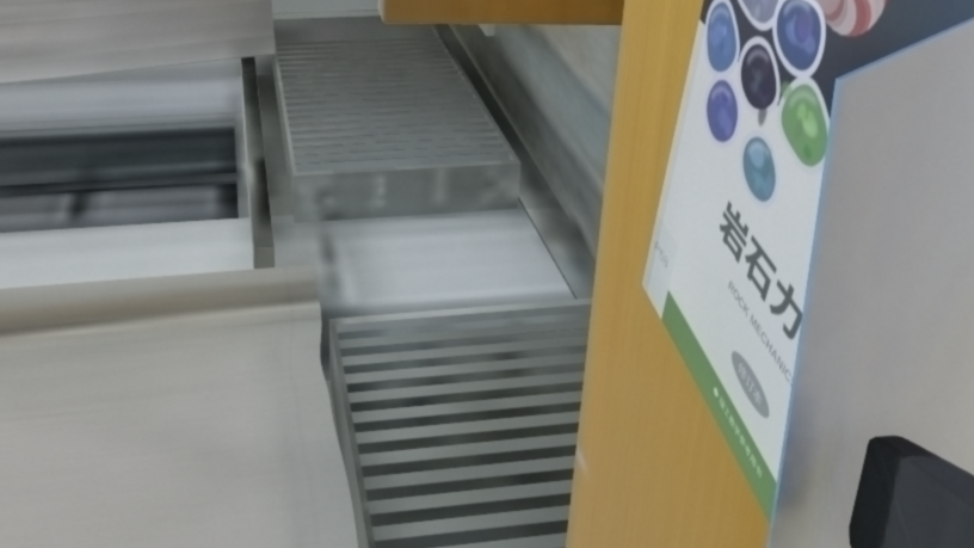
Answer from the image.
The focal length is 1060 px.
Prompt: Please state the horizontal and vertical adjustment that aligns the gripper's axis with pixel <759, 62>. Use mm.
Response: Right by 136 mm, then down by 58 mm.

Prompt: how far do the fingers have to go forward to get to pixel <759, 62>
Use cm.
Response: About 26.2 cm.

